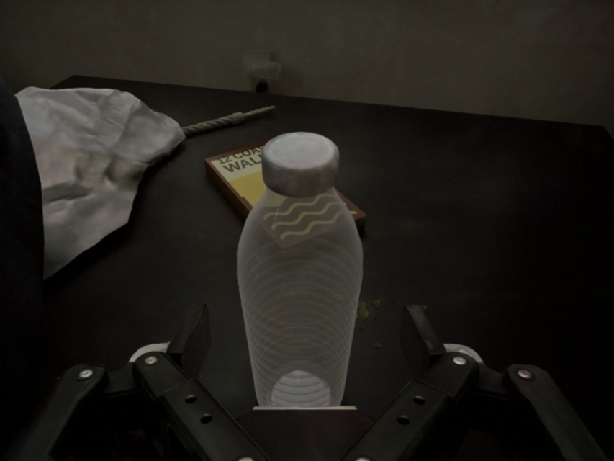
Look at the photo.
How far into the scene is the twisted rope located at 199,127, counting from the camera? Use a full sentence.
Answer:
From where the picture was taken, the twisted rope located at 199,127 is about 22.2 inches away.
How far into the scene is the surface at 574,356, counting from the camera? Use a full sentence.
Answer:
From where the picture was taken, the surface at 574,356 is about 12.1 inches away.
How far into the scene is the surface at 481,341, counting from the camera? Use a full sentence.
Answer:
From where the picture was taken, the surface at 481,341 is about 12.4 inches away.
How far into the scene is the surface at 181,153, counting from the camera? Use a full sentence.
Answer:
From where the picture was taken, the surface at 181,153 is about 20.8 inches away.
